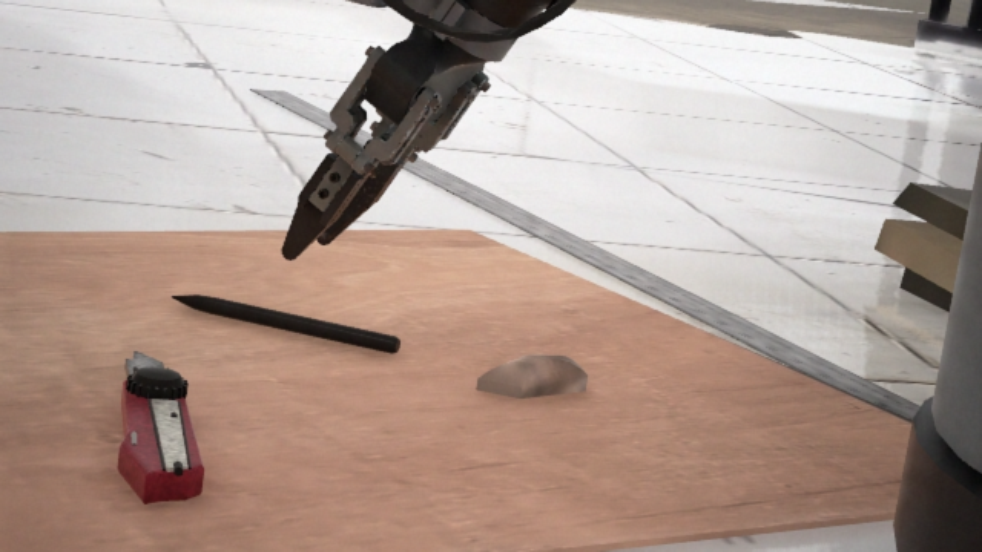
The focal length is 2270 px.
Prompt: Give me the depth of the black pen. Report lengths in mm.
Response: approx. 1138 millimetres

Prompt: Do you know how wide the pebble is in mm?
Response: approx. 22 millimetres

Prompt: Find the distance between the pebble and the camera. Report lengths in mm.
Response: approx. 1085 millimetres

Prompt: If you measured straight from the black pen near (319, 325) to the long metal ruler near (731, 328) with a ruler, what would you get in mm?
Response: approx. 277 millimetres

